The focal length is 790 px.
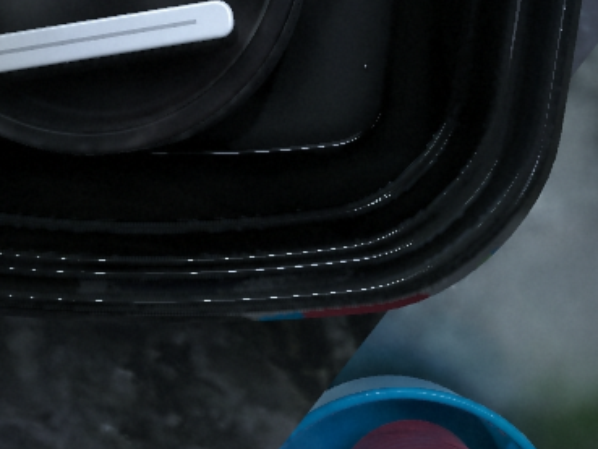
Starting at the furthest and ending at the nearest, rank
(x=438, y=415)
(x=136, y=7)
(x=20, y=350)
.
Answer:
1. (x=438, y=415)
2. (x=20, y=350)
3. (x=136, y=7)

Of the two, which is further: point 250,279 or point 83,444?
point 83,444

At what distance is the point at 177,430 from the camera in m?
0.18

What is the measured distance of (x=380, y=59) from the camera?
0.16m

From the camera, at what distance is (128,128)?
142 mm

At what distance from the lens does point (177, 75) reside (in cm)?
14.9

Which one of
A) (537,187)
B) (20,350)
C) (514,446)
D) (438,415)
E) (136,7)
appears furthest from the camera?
(438,415)

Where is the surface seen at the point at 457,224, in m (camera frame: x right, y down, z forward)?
(0.024, 0.000, 0.119)

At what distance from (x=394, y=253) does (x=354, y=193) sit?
18 millimetres

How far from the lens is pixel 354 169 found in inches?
5.88

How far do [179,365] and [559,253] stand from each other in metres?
0.19

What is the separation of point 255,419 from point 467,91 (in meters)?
0.09

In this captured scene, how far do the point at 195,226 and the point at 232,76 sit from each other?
0.03 metres

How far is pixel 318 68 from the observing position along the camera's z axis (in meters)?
0.16

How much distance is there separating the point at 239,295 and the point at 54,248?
31 mm

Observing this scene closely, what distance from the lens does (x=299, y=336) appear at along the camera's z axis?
0.17 meters

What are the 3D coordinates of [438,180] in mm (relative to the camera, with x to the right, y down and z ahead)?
(22, -7, 125)

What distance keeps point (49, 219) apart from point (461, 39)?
0.244 feet

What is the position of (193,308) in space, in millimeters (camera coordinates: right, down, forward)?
(-16, 13, 120)

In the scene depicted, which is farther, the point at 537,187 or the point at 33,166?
the point at 33,166

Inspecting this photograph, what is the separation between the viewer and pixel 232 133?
0.543ft

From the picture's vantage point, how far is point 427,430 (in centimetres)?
30.1
